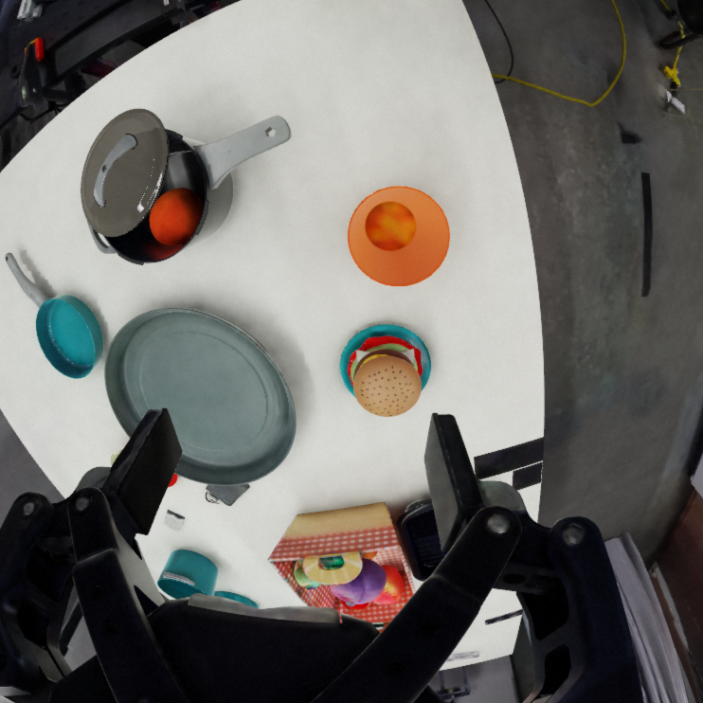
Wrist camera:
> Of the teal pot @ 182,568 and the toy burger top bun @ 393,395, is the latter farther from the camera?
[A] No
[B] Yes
[A] No
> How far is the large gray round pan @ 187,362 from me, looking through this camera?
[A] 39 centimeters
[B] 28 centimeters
[A] 39 centimeters
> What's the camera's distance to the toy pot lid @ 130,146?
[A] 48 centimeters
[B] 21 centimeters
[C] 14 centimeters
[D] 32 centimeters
[B] 21 centimeters
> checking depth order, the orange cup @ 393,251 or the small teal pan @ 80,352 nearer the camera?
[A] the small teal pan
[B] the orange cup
[B] the orange cup
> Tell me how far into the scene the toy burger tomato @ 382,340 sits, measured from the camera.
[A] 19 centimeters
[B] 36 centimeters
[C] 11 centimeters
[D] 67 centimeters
[B] 36 centimeters
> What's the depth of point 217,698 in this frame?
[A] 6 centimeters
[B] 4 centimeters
[B] 4 centimeters
